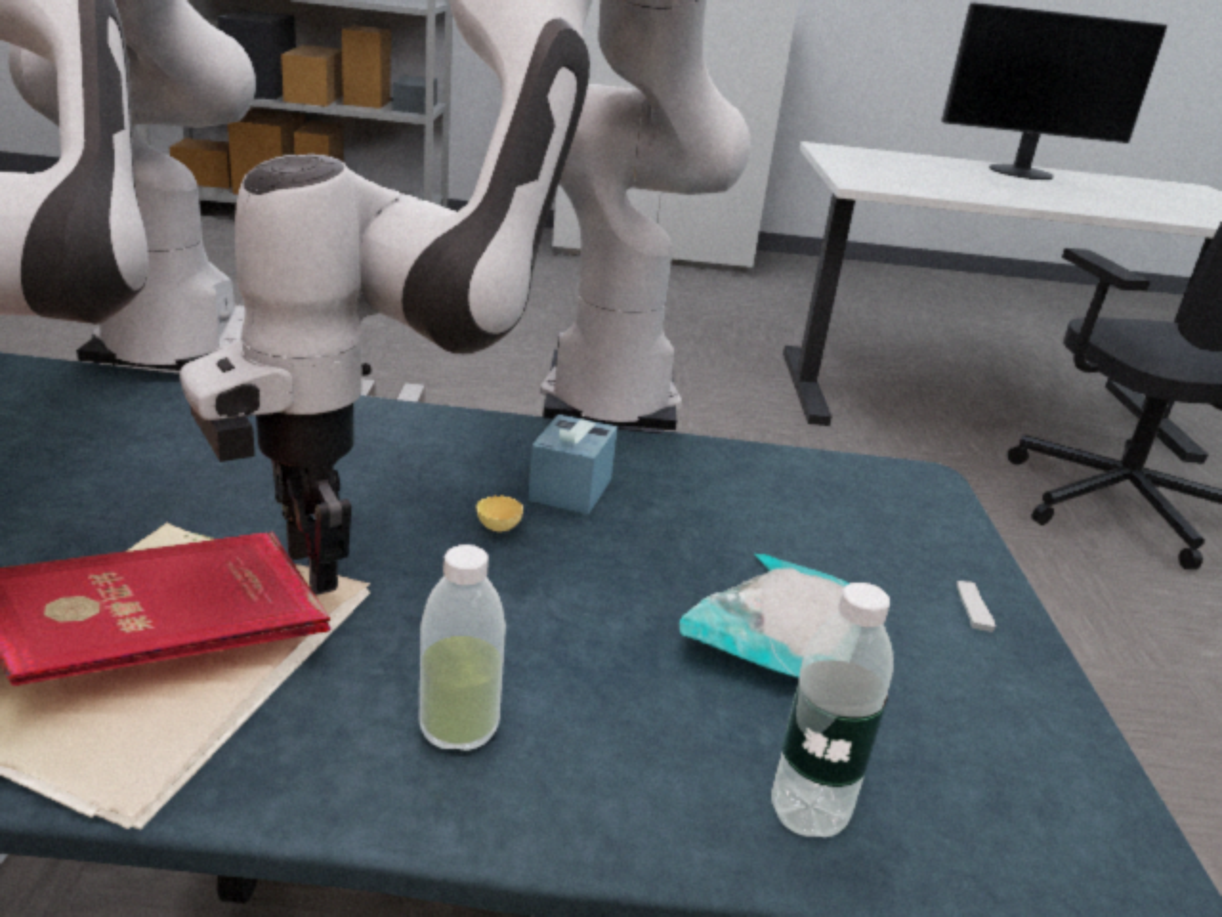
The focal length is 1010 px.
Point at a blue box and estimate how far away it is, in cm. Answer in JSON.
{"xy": [568, 482], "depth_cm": 107.6}
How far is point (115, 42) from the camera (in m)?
0.732
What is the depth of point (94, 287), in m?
0.674
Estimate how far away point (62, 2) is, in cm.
70.3
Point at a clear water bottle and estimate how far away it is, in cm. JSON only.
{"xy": [842, 698], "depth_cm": 65.5}
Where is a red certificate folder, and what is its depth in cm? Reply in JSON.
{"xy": [218, 602], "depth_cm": 80.9}
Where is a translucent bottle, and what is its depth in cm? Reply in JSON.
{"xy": [474, 640], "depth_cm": 71.1}
